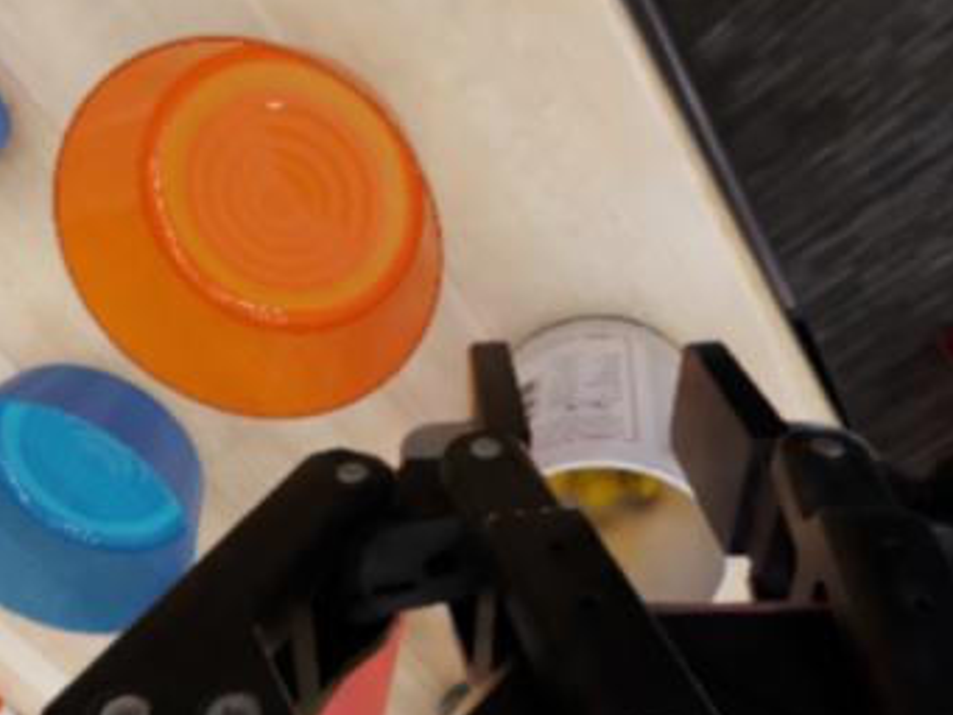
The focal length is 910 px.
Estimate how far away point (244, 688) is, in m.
0.085
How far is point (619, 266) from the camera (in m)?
0.307
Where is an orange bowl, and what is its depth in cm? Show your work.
Position in the image: (283, 177)
Edges: (56, 227), (441, 227)
Size in pixels = 441 - 56 = 385 px
True size ≈ 12.1 cm
Depth = focal length * true size / size in pixels = 910 * 12.1 / 385 = 28.6 cm
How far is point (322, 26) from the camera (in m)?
0.278
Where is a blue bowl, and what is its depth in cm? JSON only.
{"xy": [104, 523], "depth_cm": 41.7}
